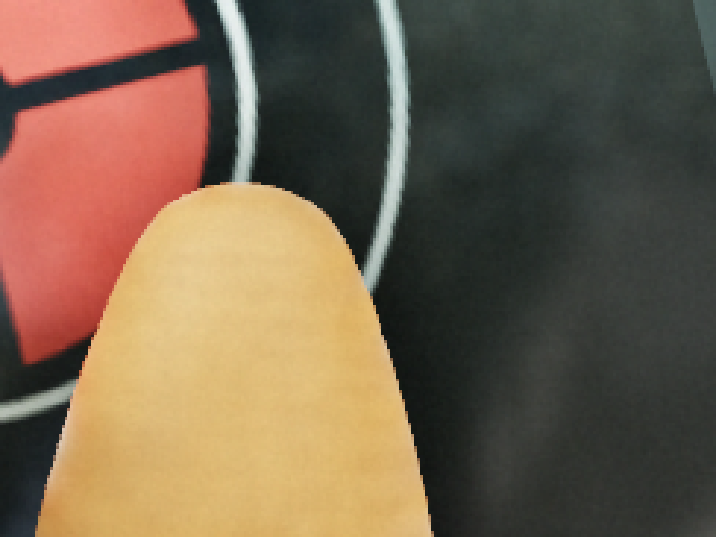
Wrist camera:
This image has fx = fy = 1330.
**Looking at this photo, what's the depth of the carrot at <259, 371>?**
10.0cm.

**How far into the scene is pixel <174, 382>, counting from the camera?**
10.0cm.

**What's the depth of pixel <148, 294> in this frame?**
10.5cm.

**distance camera pixel <652, 145>**
13.5cm.

**Say the depth of pixel <415, 479>.**
10.8cm.

**Tell me the distance from the camera to pixel <27, 394>.**
12.8cm.

**Let me know whether pixel <432, 186> is farther from the camera than 10cm. Return a boolean.**
True

**Say the depth of pixel <585, 227>.**
13.4cm.

